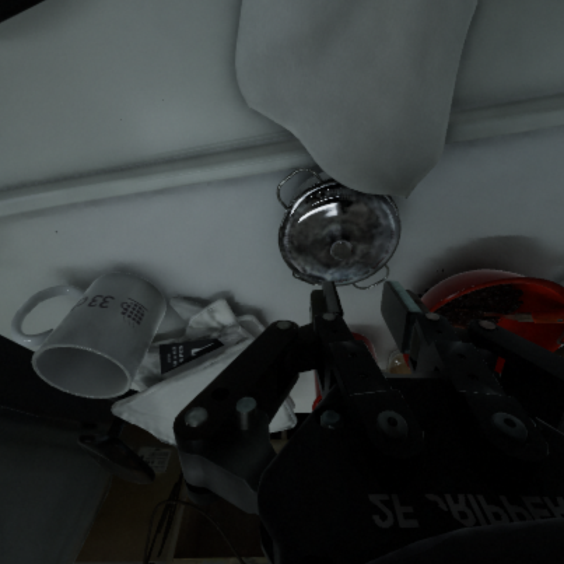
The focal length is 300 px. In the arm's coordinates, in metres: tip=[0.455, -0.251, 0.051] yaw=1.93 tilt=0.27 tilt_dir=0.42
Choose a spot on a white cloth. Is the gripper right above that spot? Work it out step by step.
White cloth: at (356, 51)
Going straight down, the gripper lands at: (339, 229)
Offset right in the picture ~ 0.000 m
Offset up in the picture ~ 0.110 m
Picture right, in the arm's axes = (cos(yaw), sin(yaw)) = (cos(1.93), sin(1.93)) = (-0.352, 0.936)
Picture up, in the arm's axes = (-sin(yaw), cos(yaw)) = (-0.936, -0.352)
Move = offset right * picture right + offset up * picture up = 0.000 * (-0.352, 0.936) + 0.110 * (-0.936, -0.352) = (-0.103, -0.039) m
Goal = tip + move = (0.455, -0.251) + (-0.103, -0.039) = (0.352, -0.290) m
Distance to move = sqrt((-0.103)**2 + (-0.039)**2) = 0.110 m
Lined up (within 0.02 m)? 0.110 >= 0.02, so no
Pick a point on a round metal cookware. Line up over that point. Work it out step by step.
Round metal cookware: at (354, 247)
Going straight down, the gripper lands at: (339, 229)
Offset right in the picture ~ 0.014 m
Offset up in the picture ~ -0.017 m
Picture right, in the arm's axes = (cos(yaw), sin(yaw)) = (cos(1.93), sin(1.93)) = (-0.352, 0.936)
Picture up, in the arm's axes = (-sin(yaw), cos(yaw)) = (-0.936, -0.352)
Move = offset right * picture right + offset up * picture up = 0.014 * (-0.352, 0.936) + (-0.017) * (-0.936, -0.352) = (0.011, 0.019) m
Goal = tip + move = (0.455, -0.251) + (0.011, 0.019) = (0.466, -0.232) m
Distance to move = sqrt(0.011**2 + 0.019**2) = 0.022 m
Lined up to begin with (within 0.02 m)? 0.022 >= 0.02, so no
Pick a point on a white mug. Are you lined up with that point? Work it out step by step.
White mug: at (104, 337)
Going straight down, the gripper lands at: (339, 229)
Offset right in the picture ~ -0.198 m
Offset up in the picture ~ -0.086 m
Picture right, in the arm's axes = (cos(yaw), sin(yaw)) = (cos(1.93), sin(1.93)) = (-0.352, 0.936)
Picture up, in the arm's axes = (-sin(yaw), cos(yaw)) = (-0.936, -0.352)
Move = offset right * picture right + offset up * picture up = -0.198 * (-0.352, 0.936) + (-0.086) * (-0.936, -0.352) = (0.150, -0.155) m
Goal = tip + move = (0.455, -0.251) + (0.150, -0.155) = (0.605, -0.406) m
Distance to move = sqrt(0.150**2 + (-0.155)**2) = 0.216 m
Lined up (within 0.02 m)? 0.216 >= 0.02, so no
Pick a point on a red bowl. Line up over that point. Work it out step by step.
Red bowl: at (546, 297)
Going straight down, the gripper lands at: (339, 229)
Offset right in the picture ~ 0.215 m
Offset up in the picture ~ -0.088 m
Picture right, in the arm's axes = (cos(yaw), sin(yaw)) = (cos(1.93), sin(1.93)) = (-0.352, 0.936)
Picture up, in the arm's axes = (-sin(yaw), cos(yaw)) = (-0.936, -0.352)
Move = offset right * picture right + offset up * picture up = 0.215 * (-0.352, 0.936) + (-0.088) * (-0.936, -0.352) = (0.007, 0.232) m
Goal = tip + move = (0.455, -0.251) + (0.007, 0.232) = (0.462, -0.019) m
Distance to move = sqrt(0.007**2 + 0.232**2) = 0.232 m
Lined up to begin with (within 0.02 m)? 0.232 >= 0.02, so no
